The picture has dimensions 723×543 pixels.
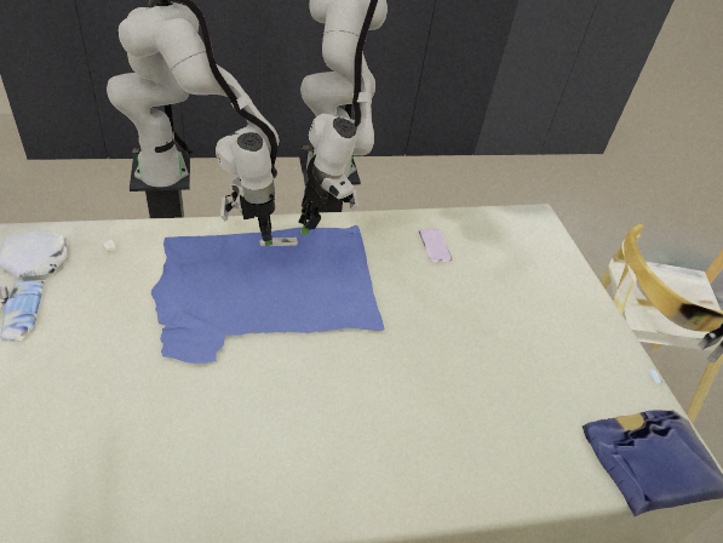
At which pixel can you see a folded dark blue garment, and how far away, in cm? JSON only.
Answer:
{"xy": [664, 468], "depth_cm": 150.5}

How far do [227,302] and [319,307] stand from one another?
27.0 cm

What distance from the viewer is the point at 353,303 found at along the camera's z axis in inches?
71.77

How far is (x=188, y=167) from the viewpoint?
87.30 inches

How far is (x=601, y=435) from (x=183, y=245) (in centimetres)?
131.7

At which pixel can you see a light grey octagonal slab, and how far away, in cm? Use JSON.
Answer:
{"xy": [46, 252], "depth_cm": 177.8}

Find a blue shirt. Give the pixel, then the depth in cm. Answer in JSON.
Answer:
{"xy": [210, 306], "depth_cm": 175.2}

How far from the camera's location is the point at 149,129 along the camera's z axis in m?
1.975

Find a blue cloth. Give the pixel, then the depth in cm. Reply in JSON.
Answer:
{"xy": [21, 303], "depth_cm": 166.5}

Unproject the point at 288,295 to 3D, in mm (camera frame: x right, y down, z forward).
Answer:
(-218, 71, 1820)

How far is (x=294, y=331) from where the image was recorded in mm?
1718

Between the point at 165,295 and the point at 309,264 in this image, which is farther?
the point at 309,264

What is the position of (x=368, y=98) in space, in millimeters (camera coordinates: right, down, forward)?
(19, -477, 1702)

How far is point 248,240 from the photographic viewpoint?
1.980m

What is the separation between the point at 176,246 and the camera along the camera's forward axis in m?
1.917

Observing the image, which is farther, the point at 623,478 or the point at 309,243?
the point at 309,243

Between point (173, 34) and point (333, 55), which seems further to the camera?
point (333, 55)

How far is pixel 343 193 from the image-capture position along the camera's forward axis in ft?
5.392

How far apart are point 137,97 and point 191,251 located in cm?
51.0

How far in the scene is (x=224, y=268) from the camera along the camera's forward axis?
1873mm

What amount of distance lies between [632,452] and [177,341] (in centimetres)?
119.6
